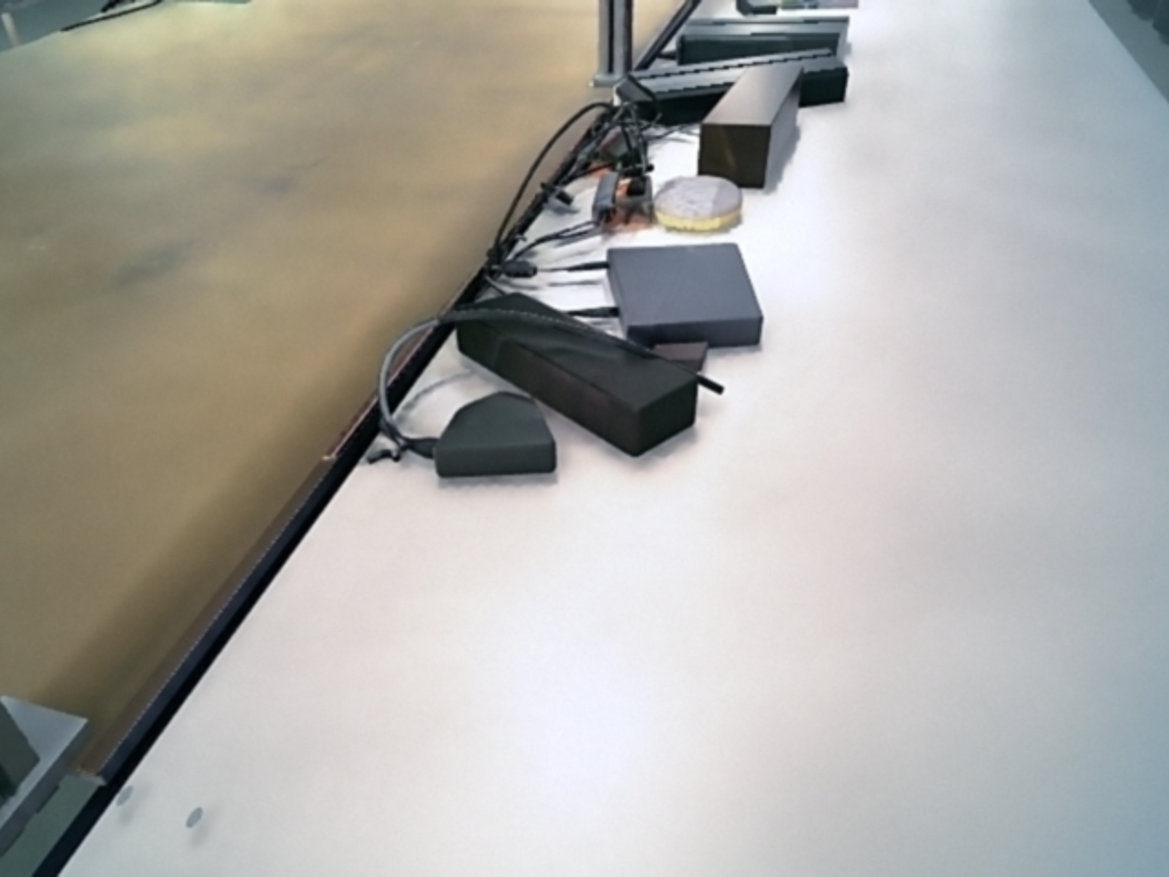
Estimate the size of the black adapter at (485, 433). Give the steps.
Actual span ≈ 7.9 cm
Opposite edges: (440, 436), (551, 431)
Apparent span = √((551 − 440)² + (436 − 431)²) = 111 px
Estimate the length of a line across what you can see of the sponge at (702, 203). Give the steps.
Actual span ≈ 9.3 cm
Opposite edges: (654, 203), (741, 203)
Apparent span = 741 − 654 = 87 px
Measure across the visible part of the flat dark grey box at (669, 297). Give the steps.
Actual span ≈ 12.4 cm
Opposite edges: (613, 299), (756, 294)
Apparent span = √((756 − 613)² + (299 − 294)²) = 143 px
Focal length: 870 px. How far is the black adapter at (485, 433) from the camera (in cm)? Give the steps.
Depth = focal length × actual span ÷ apparent span = 870 × 7.9 ÷ 111 = 61.9 cm
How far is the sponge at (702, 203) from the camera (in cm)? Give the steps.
Depth = focal length × actual span ÷ apparent span = 870 × 9.3 ÷ 87 = 93.0 cm
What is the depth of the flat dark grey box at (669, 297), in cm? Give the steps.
Depth = focal length × actual span ÷ apparent span = 870 × 12.4 ÷ 143 = 75.4 cm
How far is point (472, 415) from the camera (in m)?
0.64
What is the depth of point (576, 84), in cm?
132.2
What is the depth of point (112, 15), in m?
1.79
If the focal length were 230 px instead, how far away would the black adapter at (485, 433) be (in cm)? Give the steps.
Depth = focal length × actual span ÷ apparent span = 230 × 7.9 ÷ 111 = 16.4 cm
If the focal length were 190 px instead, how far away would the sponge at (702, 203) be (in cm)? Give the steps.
Depth = focal length × actual span ÷ apparent span = 190 × 9.3 ÷ 87 = 20.3 cm
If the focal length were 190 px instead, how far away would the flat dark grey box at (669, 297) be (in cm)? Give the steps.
Depth = focal length × actual span ÷ apparent span = 190 × 12.4 ÷ 143 = 16.5 cm
